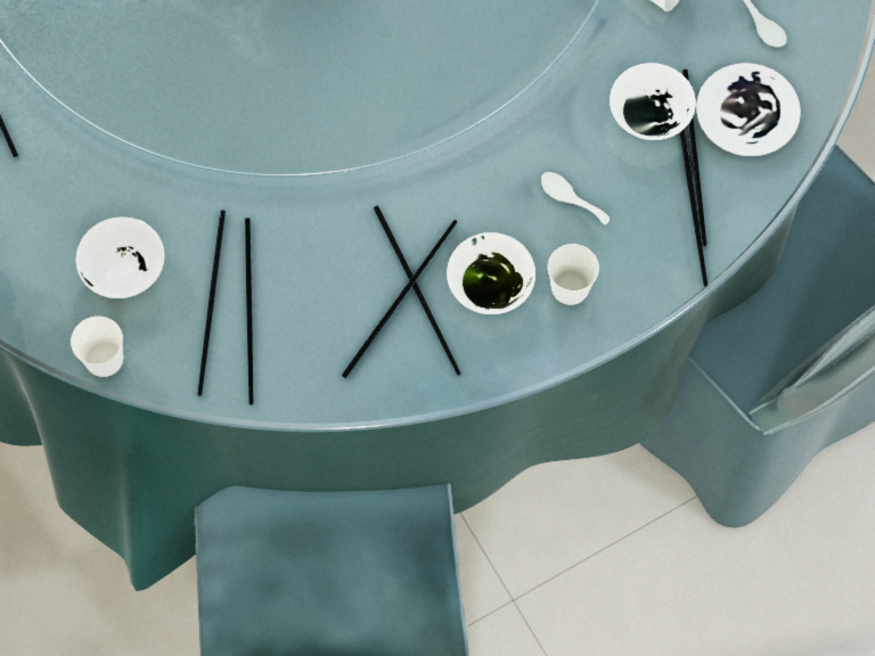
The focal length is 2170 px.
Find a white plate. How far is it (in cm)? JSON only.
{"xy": [768, 121], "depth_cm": 300.0}
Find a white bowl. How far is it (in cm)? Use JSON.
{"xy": [137, 260], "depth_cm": 291.9}
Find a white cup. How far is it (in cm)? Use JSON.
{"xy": [571, 284], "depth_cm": 290.9}
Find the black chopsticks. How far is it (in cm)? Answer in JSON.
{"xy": [684, 147], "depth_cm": 298.1}
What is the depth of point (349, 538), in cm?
310.7
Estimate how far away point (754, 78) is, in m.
3.02
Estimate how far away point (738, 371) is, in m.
3.20
